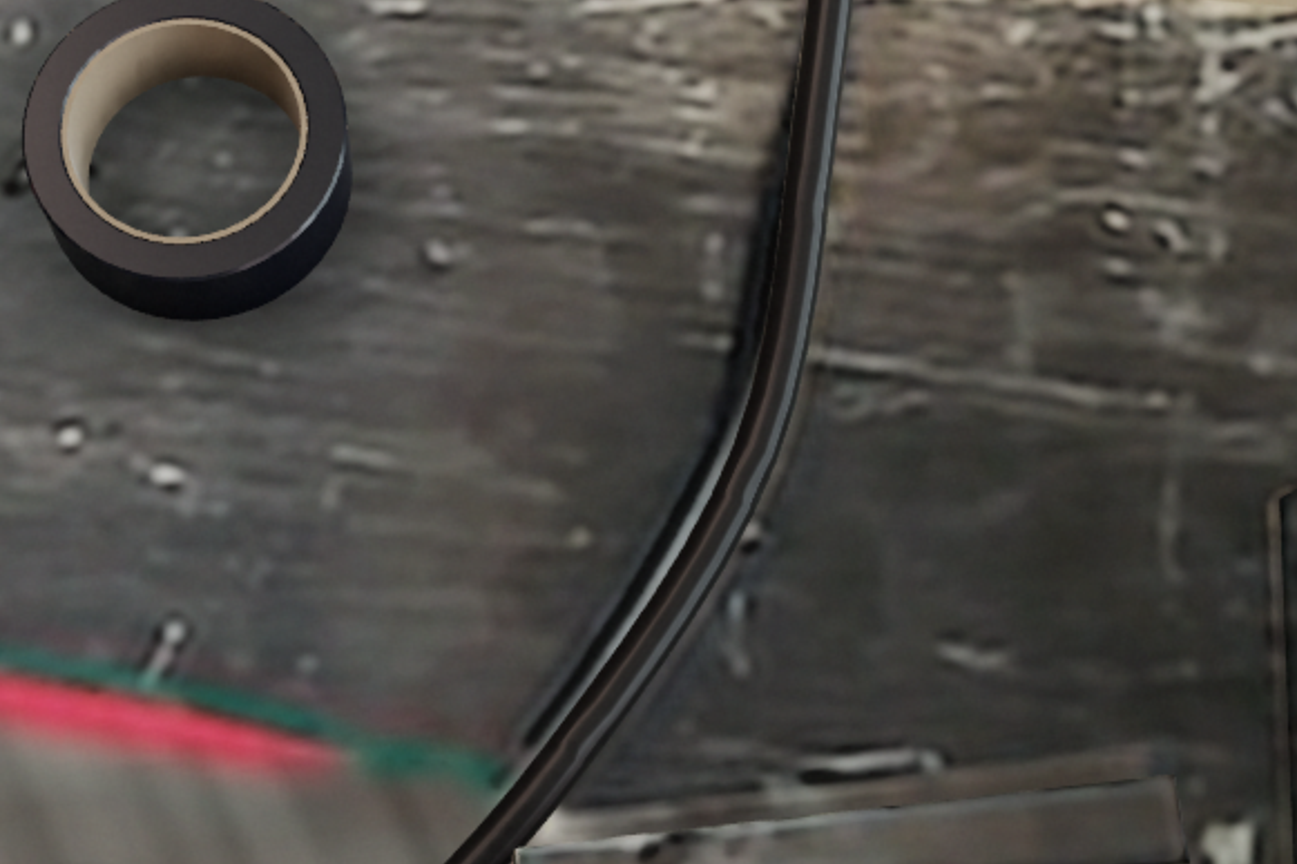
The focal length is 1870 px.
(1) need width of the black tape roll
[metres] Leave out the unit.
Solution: 0.047
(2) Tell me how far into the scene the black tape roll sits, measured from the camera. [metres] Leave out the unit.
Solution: 0.283
